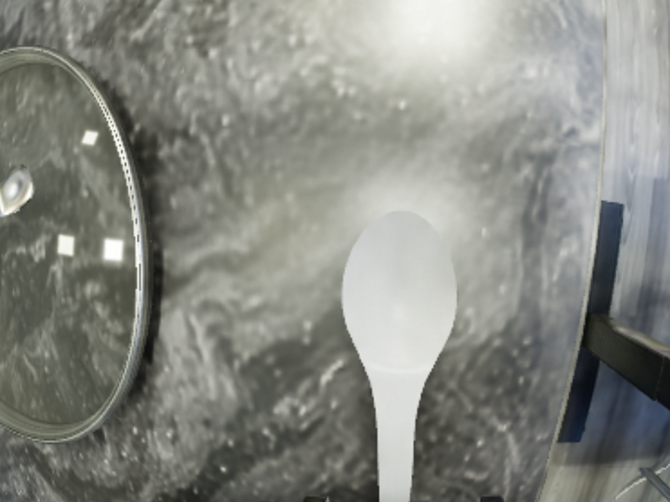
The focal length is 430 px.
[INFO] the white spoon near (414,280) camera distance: 130 millimetres
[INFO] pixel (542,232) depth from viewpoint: 126 millimetres
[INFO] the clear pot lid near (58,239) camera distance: 125 millimetres
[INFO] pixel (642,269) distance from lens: 916 millimetres
